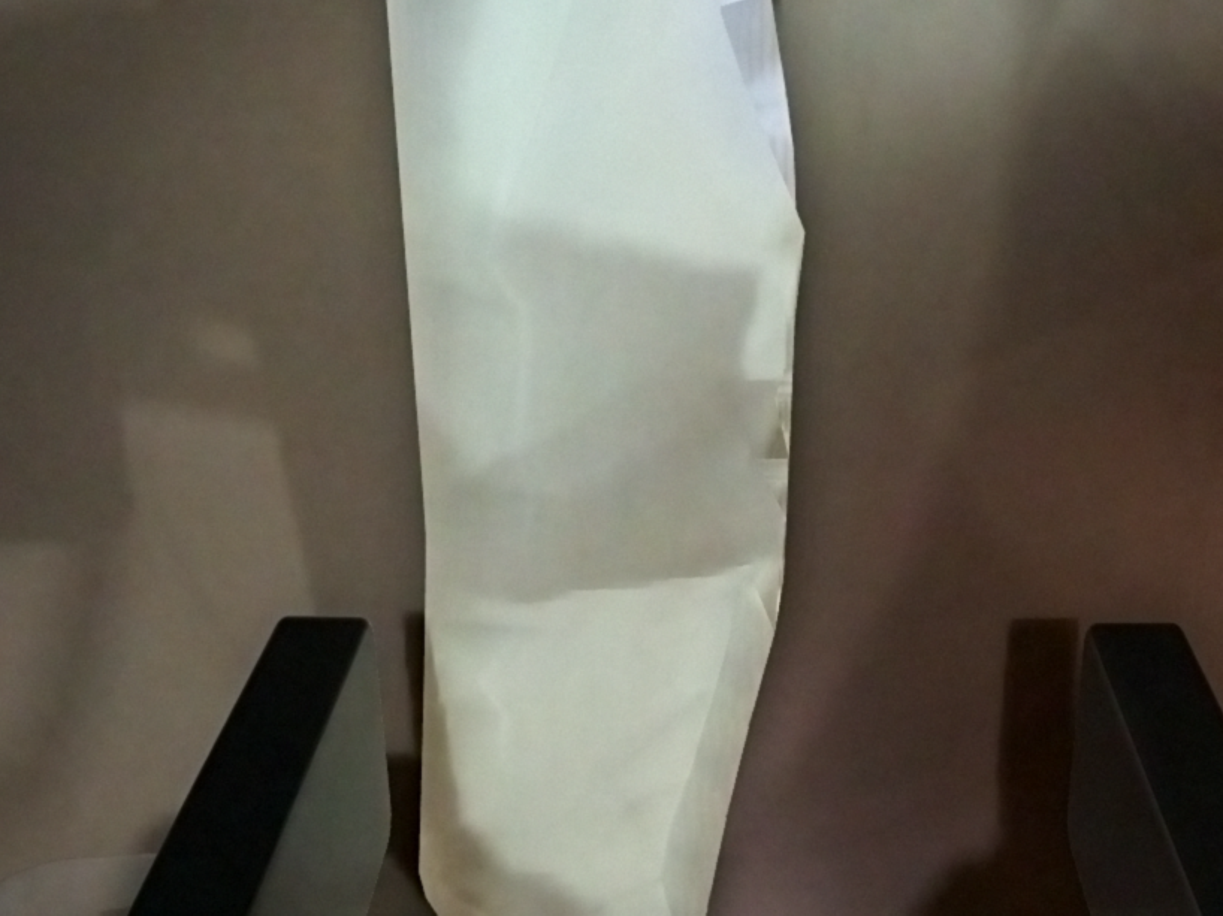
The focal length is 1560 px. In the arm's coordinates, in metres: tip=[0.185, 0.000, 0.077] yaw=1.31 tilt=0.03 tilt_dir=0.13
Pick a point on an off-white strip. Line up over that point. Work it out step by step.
Off-white strip: pixel (670, 320)
Spot straight below the gripper: (727, 557)
Gap right in the image ≈ -0.004 m
Gap up in the image ≈ 0.031 m
Image right, in the arm's axes = (cos(yaw), sin(yaw)) = (cos(1.31), sin(1.31)) = (0.258, 0.966)
Image up, in the arm's axes = (-sin(yaw), cos(yaw)) = (-0.966, 0.258)
Move = gap right × image right + gap up × image up = -0.004 × (0.258, 0.966) + 0.031 × (-0.966, 0.258) = (-0.031, 0.004) m
Target = tip + move = (0.185, 0.000) + (-0.031, 0.004) = (0.154, 0.004) m
Length of the move = √((-0.031)² + 0.004²) = 0.031 m
Lined up to begin with (within 0.02 m)? 0.031 ≥ 0.02, so no
